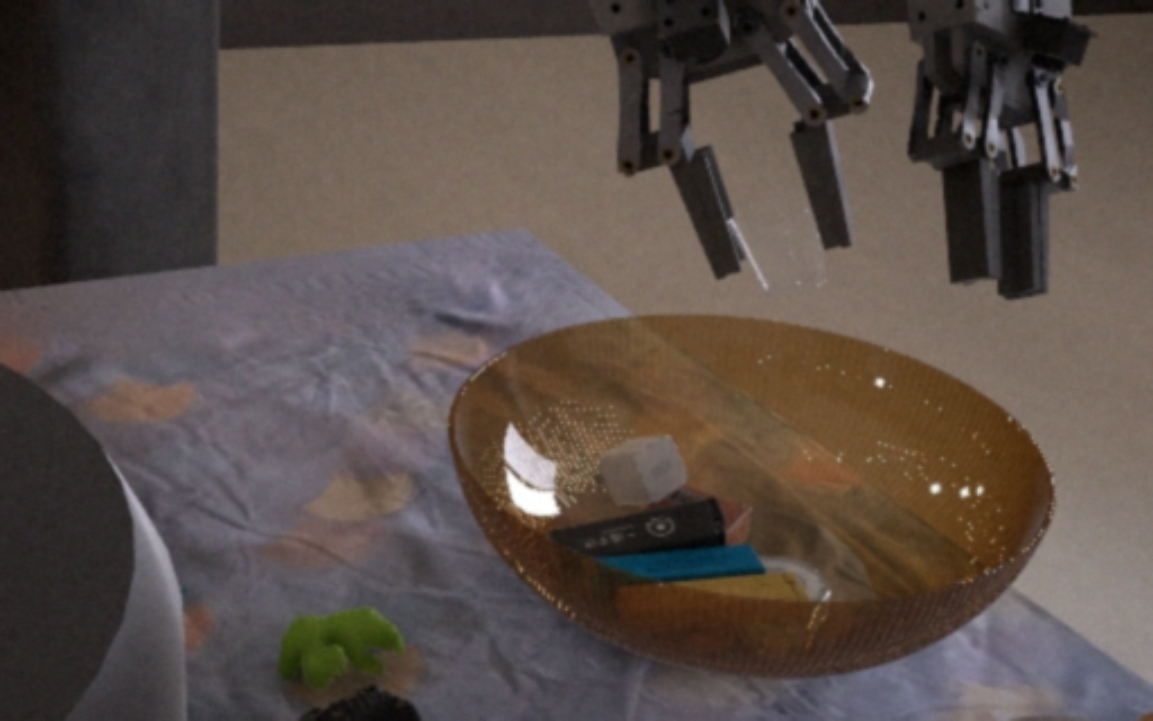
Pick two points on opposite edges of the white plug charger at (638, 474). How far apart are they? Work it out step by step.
Physical size ≈ 3.1 cm
Edge pixels: (635, 439), (642, 502)
Size in pixels = √((642 - 635)² + (502 - 439)²) = 63 px
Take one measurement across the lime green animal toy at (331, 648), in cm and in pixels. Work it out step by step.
Physical size ≈ 5.1 cm
Edge pixels: (279, 656), (402, 639)
Size in pixels = √((402 - 279)² + (656 - 639)²) = 124 px
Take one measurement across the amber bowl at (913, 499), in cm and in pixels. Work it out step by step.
Physical size ≈ 26.4 cm
Edge pixels: (453, 456), (1042, 540)
Size in pixels = √((1042 - 453)² + (540 - 456)²) = 595 px
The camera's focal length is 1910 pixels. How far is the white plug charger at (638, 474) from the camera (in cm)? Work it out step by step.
Depth = focal length · physical size / size in pixels = 1910 · 3.1 / 63 = 94.0 cm
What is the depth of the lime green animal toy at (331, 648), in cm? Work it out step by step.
Depth = focal length · physical size / size in pixels = 1910 · 5.1 / 124 = 78.6 cm
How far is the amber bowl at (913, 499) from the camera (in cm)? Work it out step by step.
Depth = focal length · physical size / size in pixels = 1910 · 26.4 / 595 = 84.7 cm
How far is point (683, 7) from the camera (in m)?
0.796
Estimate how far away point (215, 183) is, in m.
1.352
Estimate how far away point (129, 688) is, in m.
0.116
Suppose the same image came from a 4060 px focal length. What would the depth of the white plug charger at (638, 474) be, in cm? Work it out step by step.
Depth = focal length · physical size / size in pixels = 4060 · 3.1 / 63 = 199.8 cm
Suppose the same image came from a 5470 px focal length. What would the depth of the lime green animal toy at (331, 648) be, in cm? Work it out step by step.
Depth = focal length · physical size / size in pixels = 5470 · 5.1 / 124 = 225.0 cm
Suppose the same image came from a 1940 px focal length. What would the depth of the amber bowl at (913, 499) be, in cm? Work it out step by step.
Depth = focal length · physical size / size in pixels = 1940 · 26.4 / 595 = 86.1 cm
